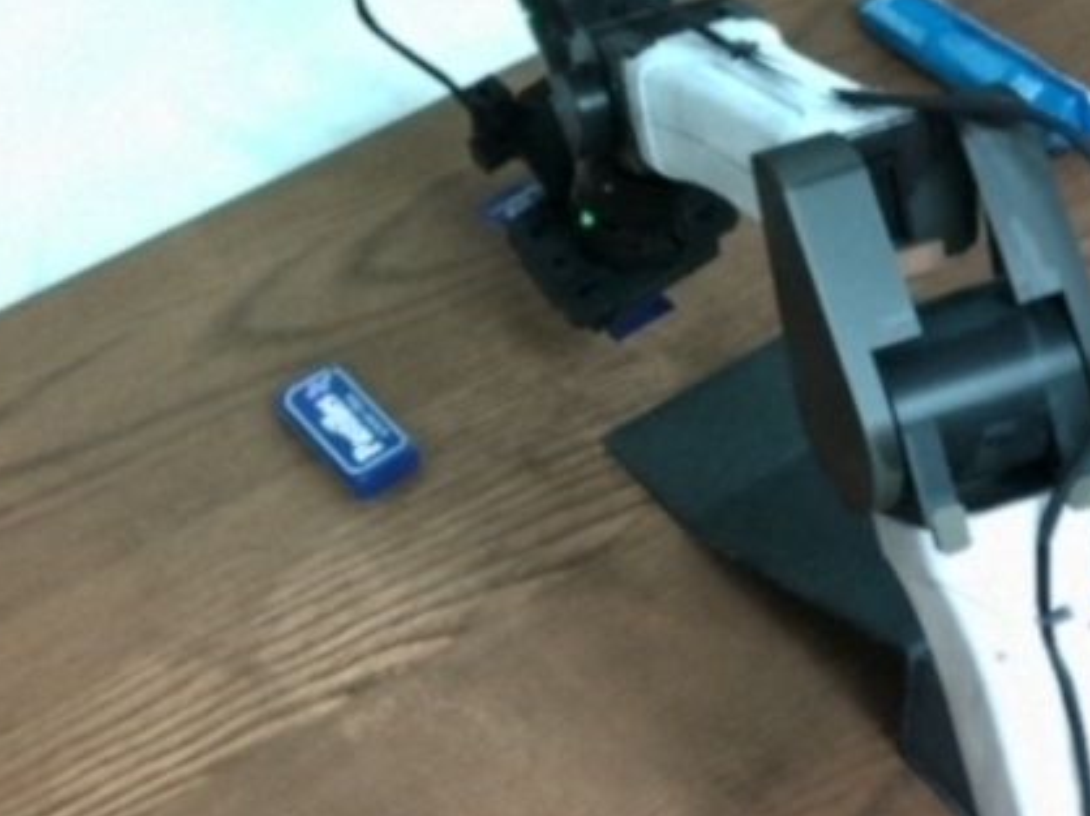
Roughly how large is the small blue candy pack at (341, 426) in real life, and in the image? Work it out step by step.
True size ≈ 8.1 cm
Opposite edges: (297, 382), (397, 482)
Size in the image = sqrt((397 - 297)^2 + (482 - 382)^2) = 141 px
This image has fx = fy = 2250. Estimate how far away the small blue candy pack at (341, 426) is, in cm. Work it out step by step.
Depth = focal length * true size / size in the image = 2250 * 8.1 / 141 = 129.3 cm
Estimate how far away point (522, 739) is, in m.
1.088
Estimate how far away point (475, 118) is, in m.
1.133
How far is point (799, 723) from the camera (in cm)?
107.9
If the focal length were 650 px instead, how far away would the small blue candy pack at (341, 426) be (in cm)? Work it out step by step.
Depth = focal length * true size / size in the image = 650 * 8.1 / 141 = 37.3 cm
